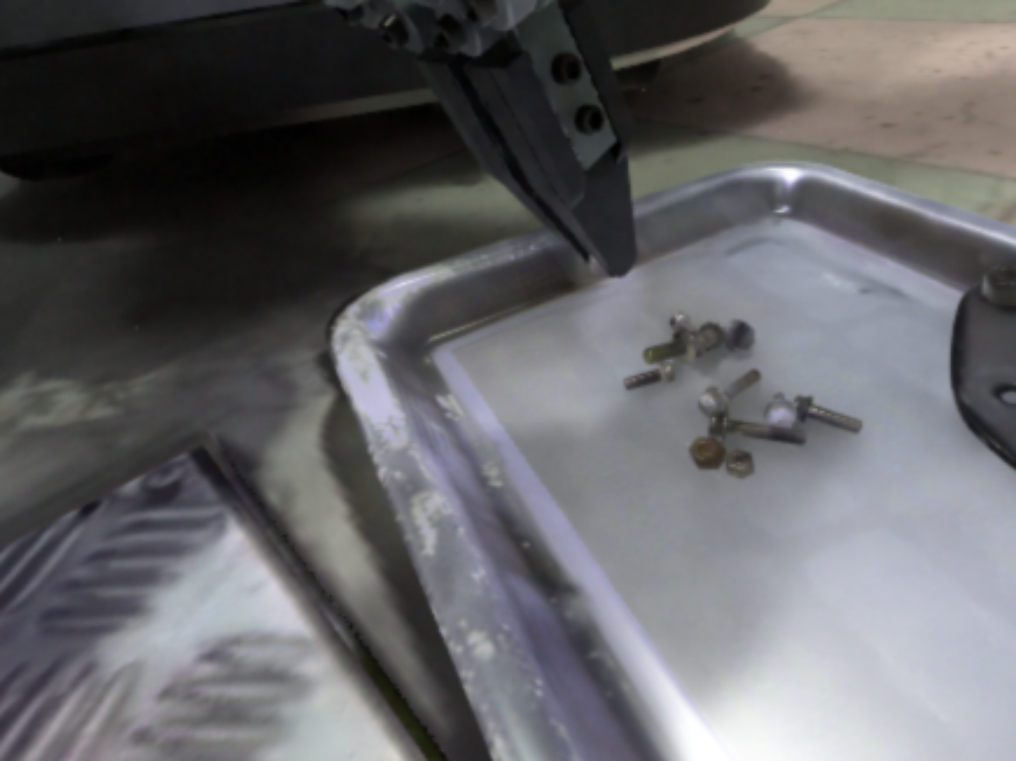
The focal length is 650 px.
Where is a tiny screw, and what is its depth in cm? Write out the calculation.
Location: (720, 423)
Edge pixels: (707, 425), (791, 428)
Size in pixels = √((791 - 707)² + (428 - 425)²) = 84 px
True size ≈ 2.2 cm
Depth = focal length · true size / size in pixels = 650 · 2.2 / 84 = 17.0 cm
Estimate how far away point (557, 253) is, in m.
0.254
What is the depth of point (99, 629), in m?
0.155
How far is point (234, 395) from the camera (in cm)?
22.9
